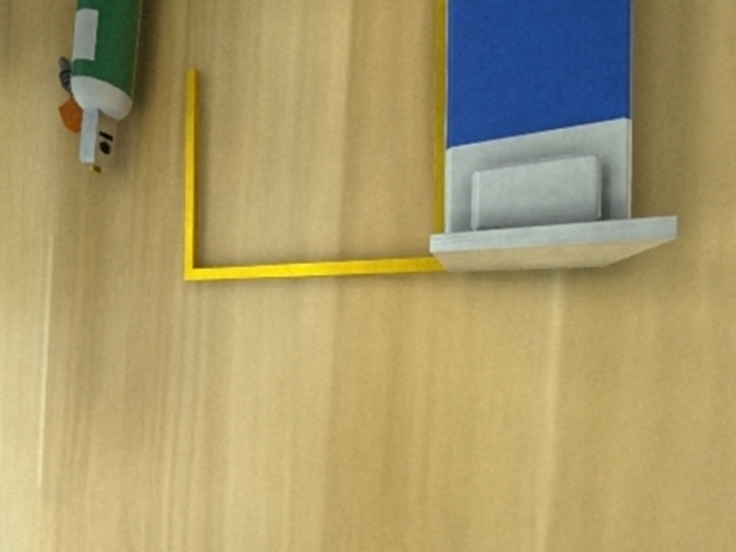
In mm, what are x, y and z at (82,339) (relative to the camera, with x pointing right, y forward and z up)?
(-194, 212, -44)

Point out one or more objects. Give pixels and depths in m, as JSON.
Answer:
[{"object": "cylinder", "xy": [98, 44], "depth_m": 0.189}, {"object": "bed", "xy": [543, 88], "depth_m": 0.112}]

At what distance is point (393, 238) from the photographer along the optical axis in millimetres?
155

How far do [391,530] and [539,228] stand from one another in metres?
0.135

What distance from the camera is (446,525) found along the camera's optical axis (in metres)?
0.135

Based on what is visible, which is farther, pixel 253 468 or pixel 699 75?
pixel 253 468

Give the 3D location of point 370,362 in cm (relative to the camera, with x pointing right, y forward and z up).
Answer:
(0.0, 15.2, -4.0)

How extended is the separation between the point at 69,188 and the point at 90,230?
3.9 cm

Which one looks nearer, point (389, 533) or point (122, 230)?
point (389, 533)

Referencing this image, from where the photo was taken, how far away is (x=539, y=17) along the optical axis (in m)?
0.115

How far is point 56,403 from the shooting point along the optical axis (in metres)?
0.216

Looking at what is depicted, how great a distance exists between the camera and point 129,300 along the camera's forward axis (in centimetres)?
20.2

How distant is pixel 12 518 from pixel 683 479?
40.7 cm

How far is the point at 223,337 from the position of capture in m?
0.177

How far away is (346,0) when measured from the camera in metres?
0.174

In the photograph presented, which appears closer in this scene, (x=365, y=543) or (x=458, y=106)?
(x=458, y=106)

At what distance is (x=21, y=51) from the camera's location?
0.851ft

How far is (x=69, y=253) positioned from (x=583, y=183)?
0.291 metres
